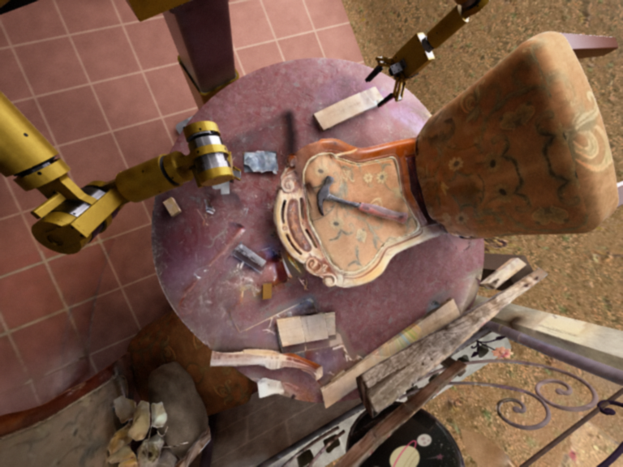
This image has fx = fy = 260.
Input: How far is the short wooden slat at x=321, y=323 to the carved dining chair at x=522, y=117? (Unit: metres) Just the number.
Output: 0.838
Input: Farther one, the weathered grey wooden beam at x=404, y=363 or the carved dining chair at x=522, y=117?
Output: weathered grey wooden beam
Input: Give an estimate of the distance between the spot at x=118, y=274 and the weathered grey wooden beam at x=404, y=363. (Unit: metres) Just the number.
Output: 1.569
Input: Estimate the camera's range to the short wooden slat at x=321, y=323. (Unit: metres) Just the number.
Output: 0.948
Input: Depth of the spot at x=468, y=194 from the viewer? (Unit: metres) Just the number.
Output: 0.840
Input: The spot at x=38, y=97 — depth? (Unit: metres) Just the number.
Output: 1.457
